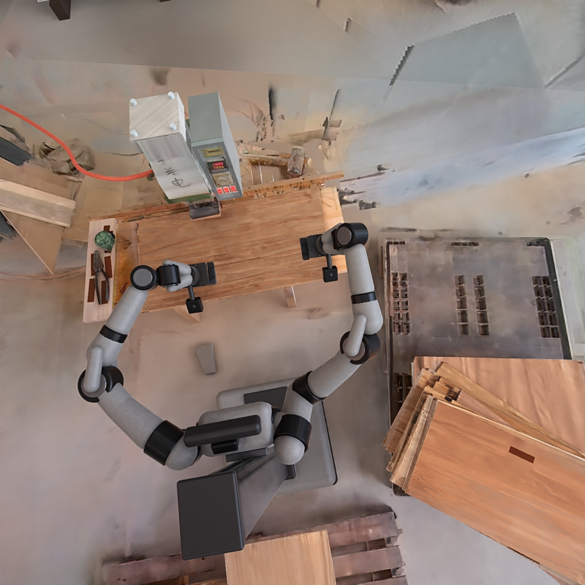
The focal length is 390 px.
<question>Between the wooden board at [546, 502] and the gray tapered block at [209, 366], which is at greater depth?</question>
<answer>The gray tapered block sits farther back.</answer>
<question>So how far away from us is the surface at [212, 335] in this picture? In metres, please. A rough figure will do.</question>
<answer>About 2.1 m.</answer>
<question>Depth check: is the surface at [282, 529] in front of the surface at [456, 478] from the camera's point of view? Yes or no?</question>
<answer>No</answer>
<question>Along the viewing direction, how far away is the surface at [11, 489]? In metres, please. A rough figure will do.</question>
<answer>Maybe 1.9 m.</answer>
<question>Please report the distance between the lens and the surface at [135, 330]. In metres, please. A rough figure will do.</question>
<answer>2.1 m from the camera.</answer>
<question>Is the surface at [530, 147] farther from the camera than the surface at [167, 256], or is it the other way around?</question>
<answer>The surface at [530, 147] is further away.</answer>
